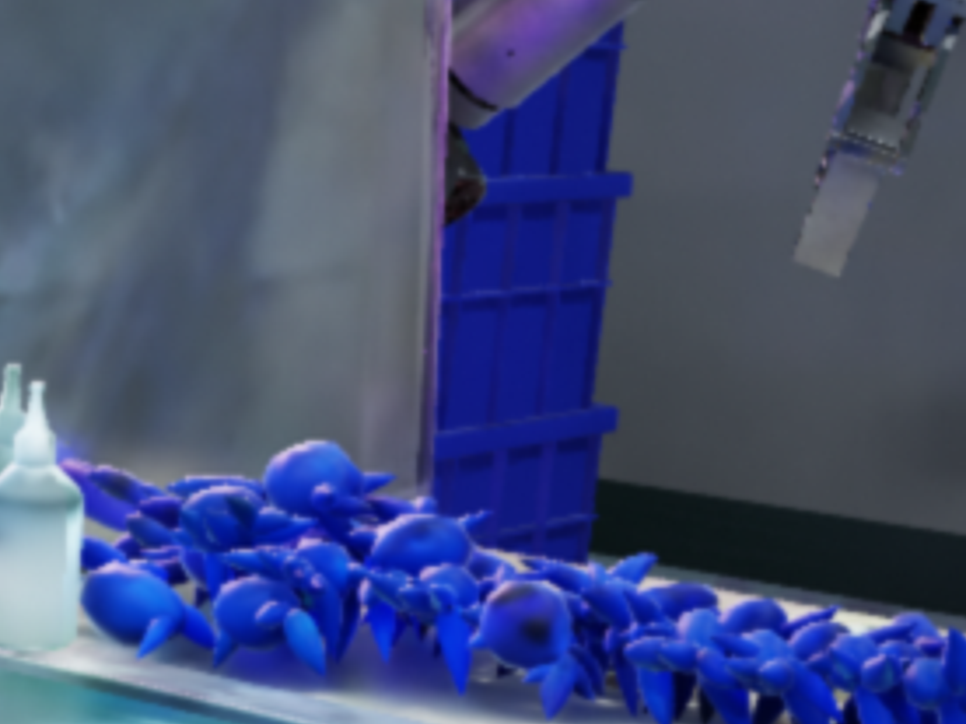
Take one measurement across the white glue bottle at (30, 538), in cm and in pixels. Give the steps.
True span ≈ 6.7 cm
Edge pixels: (26, 649), (34, 469)
Apparent span = √((34 - 26)² + (649 - 469)²) = 180 px
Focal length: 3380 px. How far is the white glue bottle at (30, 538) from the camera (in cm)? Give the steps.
Distance = focal length × true span / apparent span = 3380 × 6.7 / 180 = 125.8 cm
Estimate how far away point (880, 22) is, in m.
1.300
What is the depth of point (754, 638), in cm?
115.0
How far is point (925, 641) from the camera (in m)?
1.168
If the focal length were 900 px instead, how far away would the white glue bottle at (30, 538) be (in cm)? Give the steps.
Distance = focal length × true span / apparent span = 900 × 6.7 / 180 = 33.5 cm
